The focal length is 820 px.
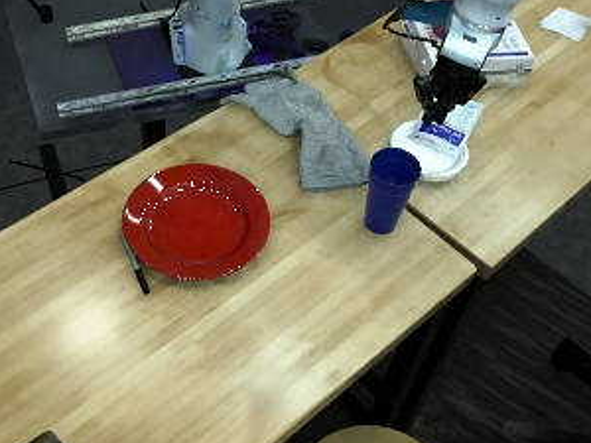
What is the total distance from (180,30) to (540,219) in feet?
2.874

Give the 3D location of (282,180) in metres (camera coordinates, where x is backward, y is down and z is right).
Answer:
(-1.553, -0.078, -0.025)

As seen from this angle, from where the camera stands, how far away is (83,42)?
1952 mm

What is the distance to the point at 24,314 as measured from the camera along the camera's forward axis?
1318 mm

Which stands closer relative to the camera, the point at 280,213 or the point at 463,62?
the point at 463,62

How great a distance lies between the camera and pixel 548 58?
185.4 centimetres

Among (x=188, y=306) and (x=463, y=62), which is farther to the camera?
(x=188, y=306)

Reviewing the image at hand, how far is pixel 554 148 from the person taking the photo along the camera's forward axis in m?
1.677

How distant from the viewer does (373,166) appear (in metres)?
1.432

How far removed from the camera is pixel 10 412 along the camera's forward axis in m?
1.212

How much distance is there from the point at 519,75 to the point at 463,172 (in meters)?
0.286

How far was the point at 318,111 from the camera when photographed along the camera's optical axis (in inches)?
65.22

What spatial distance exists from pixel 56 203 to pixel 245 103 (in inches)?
16.89

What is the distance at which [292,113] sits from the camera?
1.638m

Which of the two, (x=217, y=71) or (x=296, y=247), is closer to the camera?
(x=296, y=247)

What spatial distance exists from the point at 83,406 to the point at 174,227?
1.201ft

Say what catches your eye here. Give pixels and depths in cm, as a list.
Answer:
- red plate (160, 231): 144.5 cm
- blue cup (385, 189): 138.4 cm
- white paper (572, 30): 192.1 cm
- white plate (436, 168): 159.3 cm
- grey cloth (306, 113): 164.0 cm

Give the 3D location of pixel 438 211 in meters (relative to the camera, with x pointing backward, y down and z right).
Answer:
(-1.542, -0.018, 0.267)
